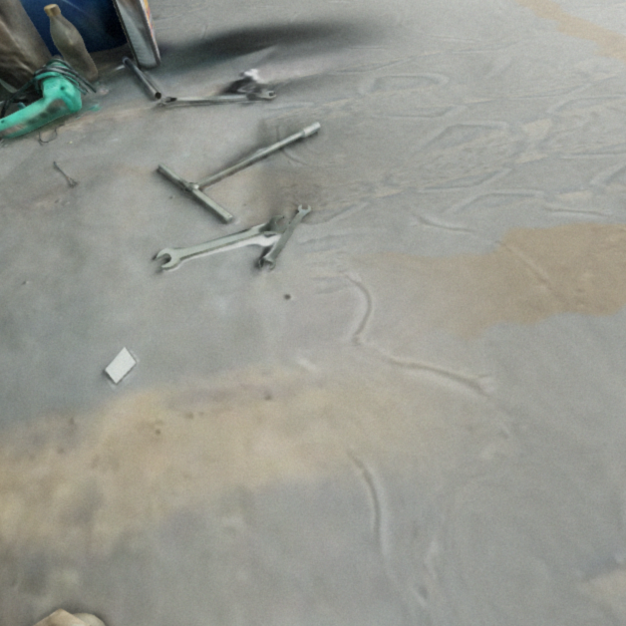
Query: distance camera the surface at (140, 65)
Answer in cm.
Result: 56.3
Query: Along the viewing direction, how far away is the surface at (153, 27) in cm?
Result: 60.2
Query: What's the as-the-crow-flies distance from the surface at (219, 171) to the surface at (79, 618) in cm?
Result: 51.6
Query: How much farther away does the surface at (219, 171) sit than the surface at (79, 618) in cm?
Result: 18.8
